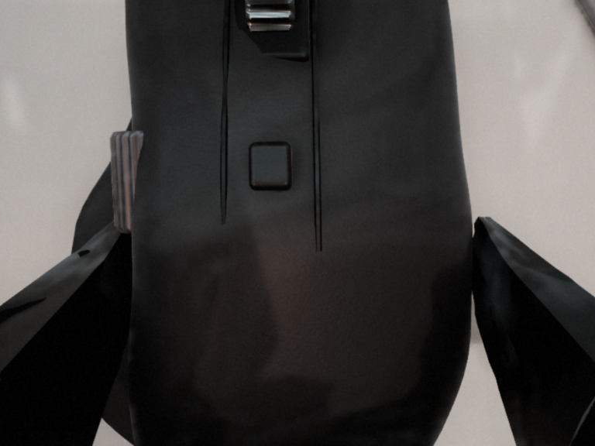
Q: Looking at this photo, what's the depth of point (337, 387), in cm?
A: 8.4 cm
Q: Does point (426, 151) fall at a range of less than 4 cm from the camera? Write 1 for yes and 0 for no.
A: 0
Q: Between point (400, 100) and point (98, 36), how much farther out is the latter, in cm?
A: 6.3 cm
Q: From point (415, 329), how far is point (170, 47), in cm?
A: 5.8 cm
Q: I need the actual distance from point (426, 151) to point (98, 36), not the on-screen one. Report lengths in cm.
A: 10.4 cm
